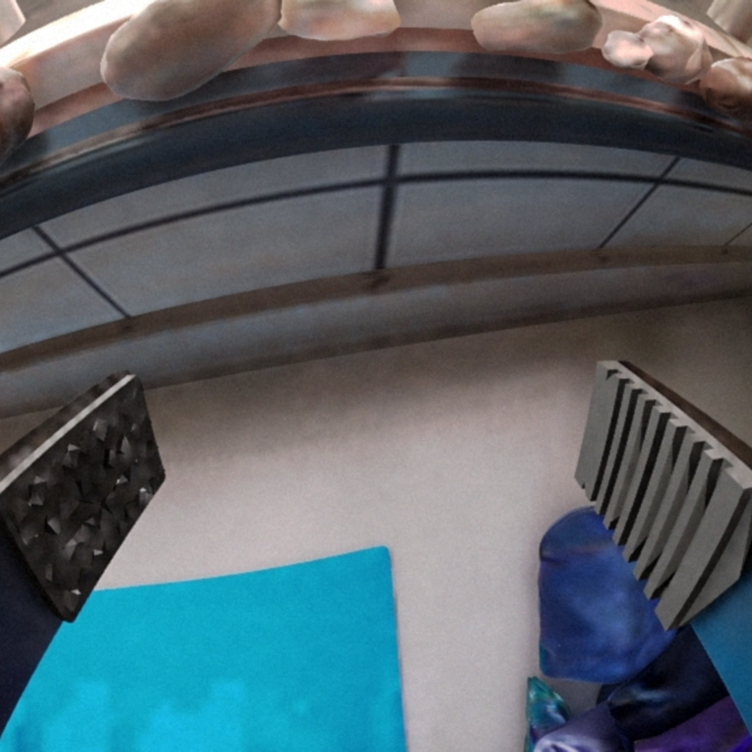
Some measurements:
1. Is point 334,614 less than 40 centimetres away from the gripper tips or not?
yes
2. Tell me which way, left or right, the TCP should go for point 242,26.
left
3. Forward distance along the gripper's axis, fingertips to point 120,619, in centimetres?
~8.0 centimetres
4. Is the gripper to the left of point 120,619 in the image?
no
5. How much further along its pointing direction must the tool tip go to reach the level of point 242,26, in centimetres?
~4.2 centimetres
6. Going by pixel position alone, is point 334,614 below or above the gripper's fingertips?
below
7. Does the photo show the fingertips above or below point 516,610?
above
